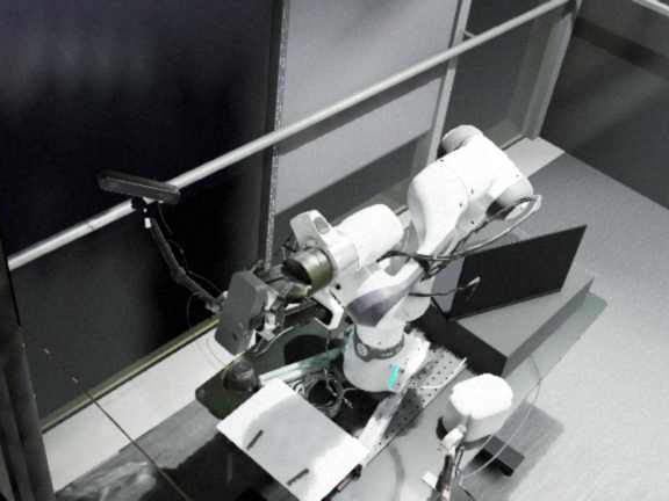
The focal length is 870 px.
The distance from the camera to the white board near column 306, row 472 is 1.93 metres.
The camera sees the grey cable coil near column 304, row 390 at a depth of 2.14 metres.
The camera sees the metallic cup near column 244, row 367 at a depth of 2.12 metres.
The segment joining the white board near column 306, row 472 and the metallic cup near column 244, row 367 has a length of 0.32 metres.
